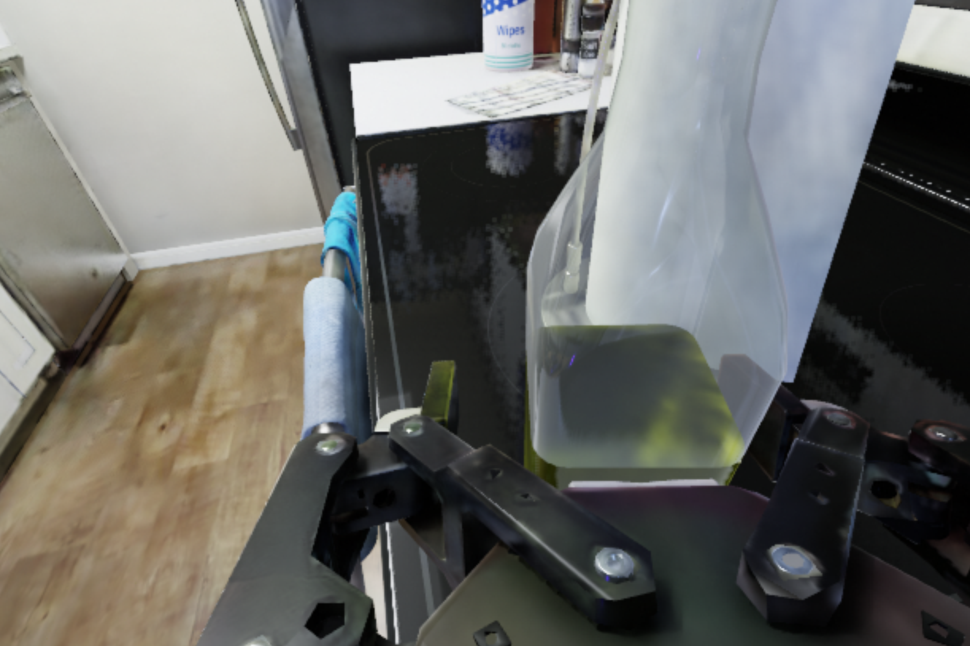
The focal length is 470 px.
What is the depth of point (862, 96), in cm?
20.1
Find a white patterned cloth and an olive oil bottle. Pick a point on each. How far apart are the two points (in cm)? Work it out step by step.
White patterned cloth: pixel (488, 97), depth ~ 84.7 cm
Olive oil bottle: pixel (634, 267), depth ~ 9.1 cm
Difference across the image ~ 39.0 cm
Depth difference = 84.7 - 9.1 = 75.6 cm
Straight-line distance = sqrt(difference across the image**2 + depth difference**2) = sqrt(39.0**2 + 75.6**2) = 85.1 cm
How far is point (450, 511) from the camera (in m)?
0.09
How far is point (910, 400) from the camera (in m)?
0.29
